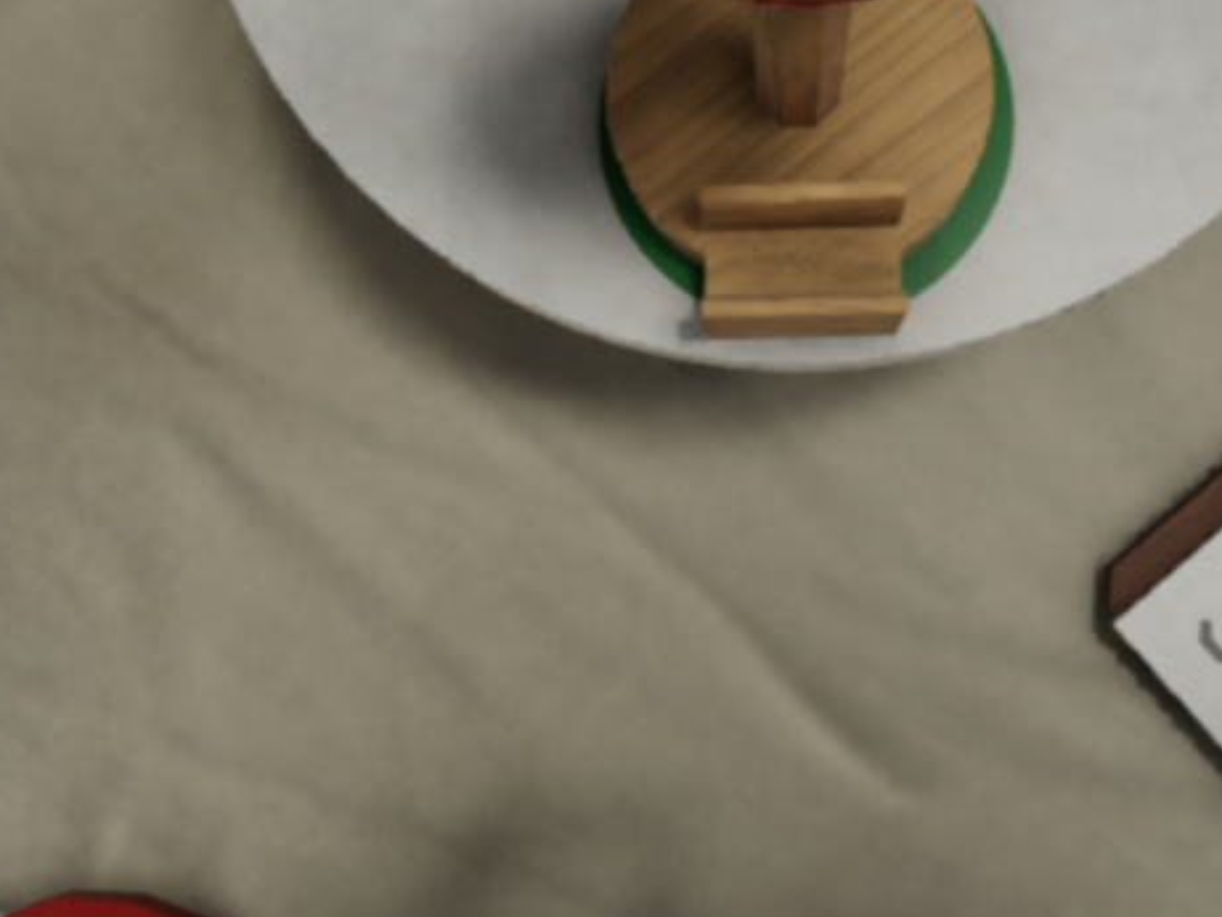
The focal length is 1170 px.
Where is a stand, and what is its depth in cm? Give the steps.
Location: (862, 102)
Edges: (604, 94), (994, 94)
Apparent size = 994 - 604 = 390 px
True size ≈ 5.2 cm
Depth = focal length * true size / apparent size = 1170 * 5.2 / 390 = 15.6 cm
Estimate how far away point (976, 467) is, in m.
0.241
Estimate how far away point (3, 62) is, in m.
0.255
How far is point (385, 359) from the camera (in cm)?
24.8
